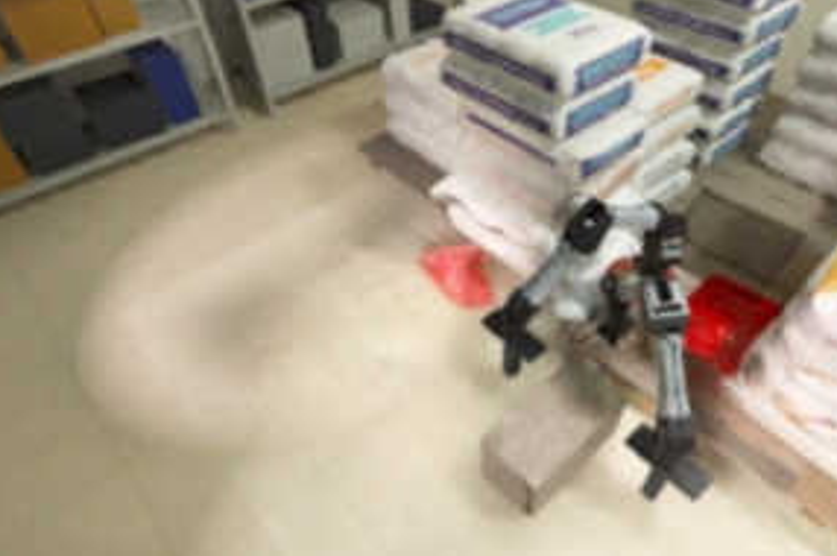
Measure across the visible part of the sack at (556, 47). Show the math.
True size ≈ 55.7 cm
Endpoints: (446, 11), (625, 71)
Size in the image = √((625 - 446)² + (71 - 11)²) = 189 px
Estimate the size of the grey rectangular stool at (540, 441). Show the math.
True size ≈ 42.1 cm
Endpoints: (497, 485), (605, 377)
Size in the image = √((605 - 497)² + (485 - 377)²) = 153 px
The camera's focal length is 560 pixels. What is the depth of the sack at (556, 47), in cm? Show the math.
Distance = focal length × true size / size in the image = 560 × 55.7 / 189 = 165.0 cm
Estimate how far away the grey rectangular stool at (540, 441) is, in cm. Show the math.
Distance = focal length × true size / size in the image = 560 × 42.1 / 153 = 154.1 cm
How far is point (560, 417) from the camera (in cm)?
150.8
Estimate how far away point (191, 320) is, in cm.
202.7
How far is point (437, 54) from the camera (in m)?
2.395
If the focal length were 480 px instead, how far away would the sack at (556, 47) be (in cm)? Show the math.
Distance = focal length × true size / size in the image = 480 × 55.7 / 189 = 141.5 cm
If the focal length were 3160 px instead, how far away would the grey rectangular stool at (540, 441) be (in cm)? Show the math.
Distance = focal length × true size / size in the image = 3160 × 42.1 / 153 = 869.5 cm
